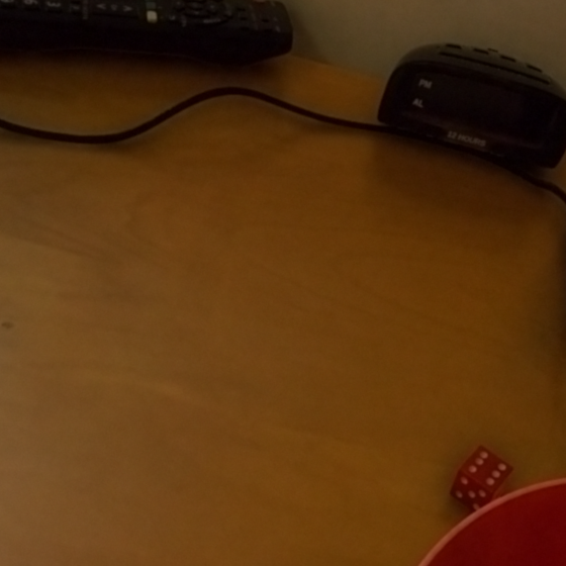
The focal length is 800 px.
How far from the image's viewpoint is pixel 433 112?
1.397 ft

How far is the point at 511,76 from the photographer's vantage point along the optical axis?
41.1 cm

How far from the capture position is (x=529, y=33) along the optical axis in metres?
0.47

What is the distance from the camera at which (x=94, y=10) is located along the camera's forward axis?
44.3 cm

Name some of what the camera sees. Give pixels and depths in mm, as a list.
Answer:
- black remote (117,17): 445 mm

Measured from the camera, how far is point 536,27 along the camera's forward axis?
0.47m

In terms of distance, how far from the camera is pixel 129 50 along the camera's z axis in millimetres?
455
